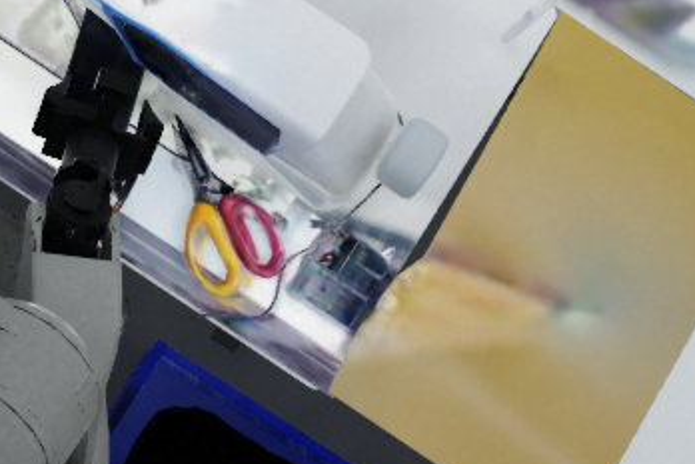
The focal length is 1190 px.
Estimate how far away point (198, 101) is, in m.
1.211
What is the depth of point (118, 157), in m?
1.297
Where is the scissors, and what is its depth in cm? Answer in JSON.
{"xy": [206, 203], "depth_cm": 136.5}
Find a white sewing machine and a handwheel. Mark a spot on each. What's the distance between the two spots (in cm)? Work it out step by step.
White sewing machine: pixel (232, 93), depth ≈ 116.3 cm
Handwheel: pixel (418, 149), depth ≈ 118.7 cm
Difference across the image ≈ 19.4 cm
Depth difference = 118.7 - 116.3 = 2.4 cm
Total distance = √(difference across the image² + depth difference²) = √(19.4² + 2.4²) = 19.5 cm
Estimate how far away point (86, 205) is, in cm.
117.1
